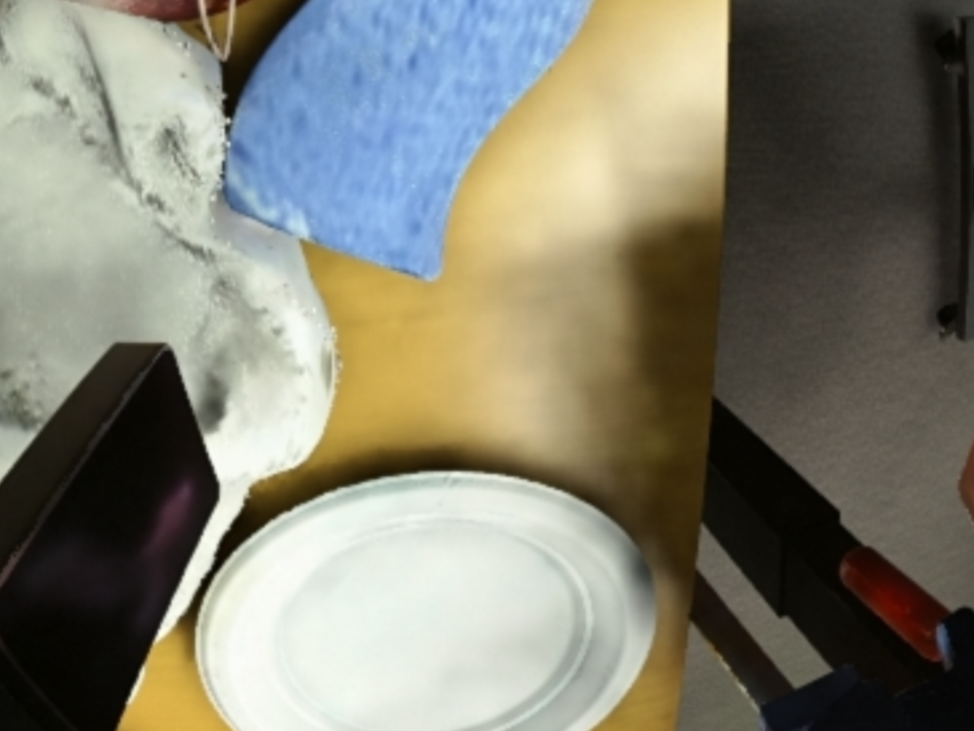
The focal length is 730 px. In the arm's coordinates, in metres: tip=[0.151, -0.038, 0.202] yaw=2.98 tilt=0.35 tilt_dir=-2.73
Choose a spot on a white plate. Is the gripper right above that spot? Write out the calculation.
White plate: at (440, 681)
Where the gripper would land: (451, 192)
Offset right in the image ≈ -0.016 m
Offset up in the image ≈ -0.196 m
Image right, in the arm's axes = (cos(yaw), sin(yaw)) = (cos(2.98), sin(2.98)) = (-0.987, 0.161)
Image up, in the arm's axes = (-sin(yaw), cos(yaw)) = (-0.161, -0.987)
Move = offset right · image right + offset up · image up = -0.016 · (-0.987, 0.161) + (-0.196) · (-0.161, -0.987) = (0.047, 0.191) m
Target = tip + move = (0.151, -0.038) + (0.047, 0.191) = (0.198, 0.153) m
Distance to move = √(0.047² + 0.191²) = 0.197 m
Lined up (within 0.02 m)? 0.197 ≥ 0.02, so no
